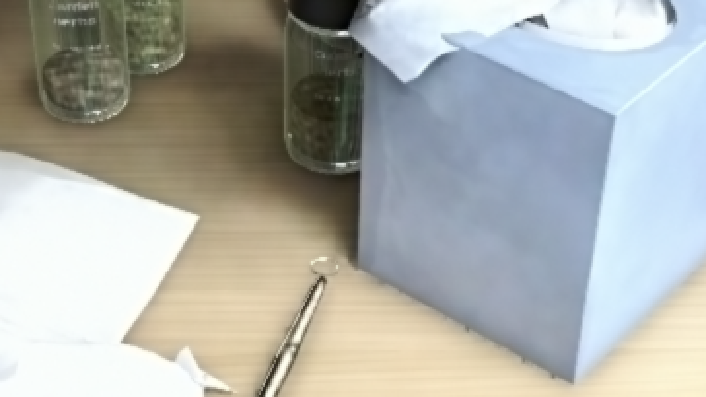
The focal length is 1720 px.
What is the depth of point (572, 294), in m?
0.657
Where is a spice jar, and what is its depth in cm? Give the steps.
Pixel: (88, 18)
Opposite edges: (35, 45), (125, 38)
Span in the image = √((125 − 35)² + (45 − 38)²) = 90 px
Actual span ≈ 4.0 cm
Distance from the camera = focal length × actual span ÷ span in the image = 1720 × 4.0 ÷ 90 = 76.4 cm
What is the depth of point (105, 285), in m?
0.684
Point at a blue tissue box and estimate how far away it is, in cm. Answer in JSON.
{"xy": [603, 205], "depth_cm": 62.5}
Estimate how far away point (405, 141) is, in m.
0.671
